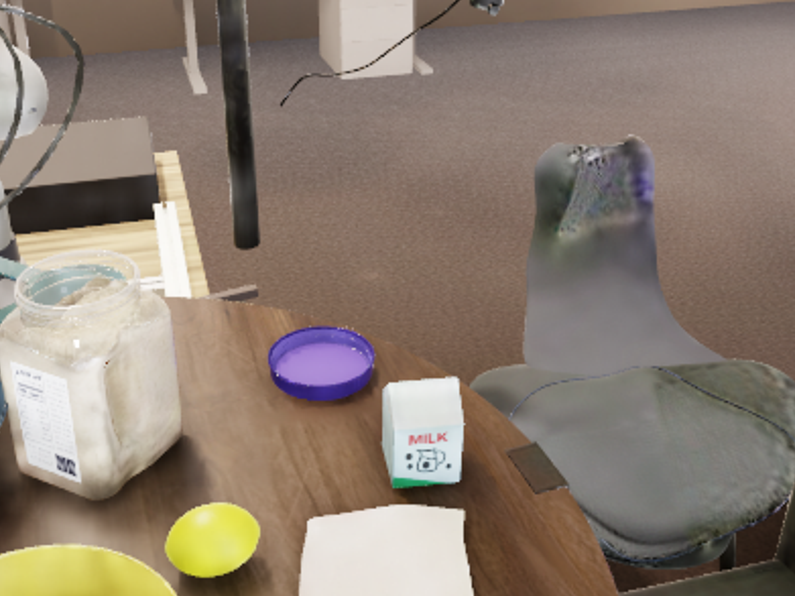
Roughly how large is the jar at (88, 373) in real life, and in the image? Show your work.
True span ≈ 18.3 cm
Edge pixels: (73, 250), (104, 498)
Span in the image = √((104 - 73)² + (498 - 250)²) = 250 px
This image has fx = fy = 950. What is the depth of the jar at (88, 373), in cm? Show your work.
Depth = focal length · true span / span in the image = 950 · 18.3 / 250 = 69.5 cm
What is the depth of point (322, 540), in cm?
64.2
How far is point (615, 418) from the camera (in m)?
1.769
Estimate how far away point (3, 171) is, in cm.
166.9
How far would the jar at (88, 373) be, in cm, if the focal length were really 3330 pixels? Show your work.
Depth = focal length · true span / span in the image = 3330 · 18.3 / 250 = 243.8 cm
